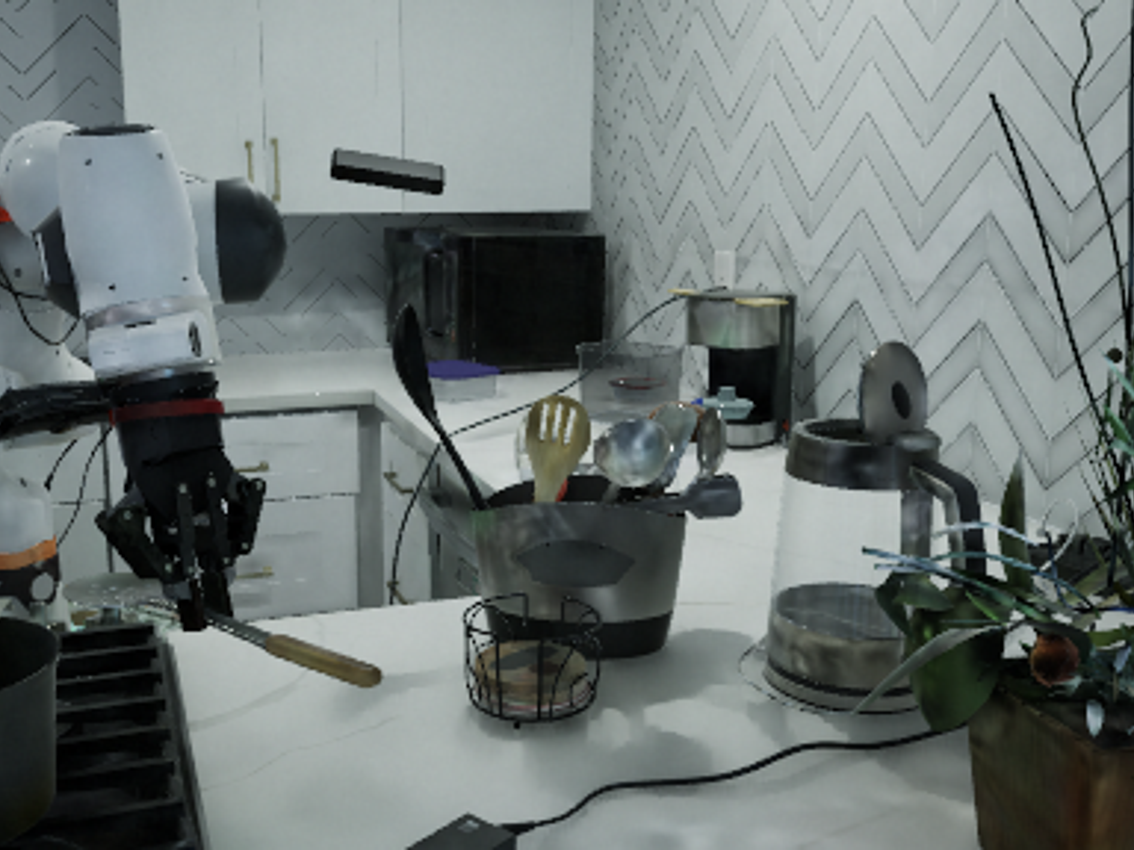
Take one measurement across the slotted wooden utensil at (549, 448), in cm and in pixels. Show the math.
Actual size ≈ 5.7 cm
Edges: (525, 448), (587, 448)
Size in the image = 587 - 525 = 62 px
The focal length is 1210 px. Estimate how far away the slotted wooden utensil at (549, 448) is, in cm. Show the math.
Depth = focal length × actual size / size in the image = 1210 × 5.7 / 62 = 111.2 cm
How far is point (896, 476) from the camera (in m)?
1.02
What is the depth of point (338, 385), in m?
2.72
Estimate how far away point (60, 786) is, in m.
0.88
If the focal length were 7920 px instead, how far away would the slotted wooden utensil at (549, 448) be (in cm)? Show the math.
Depth = focal length × actual size / size in the image = 7920 × 5.7 / 62 = 728.1 cm
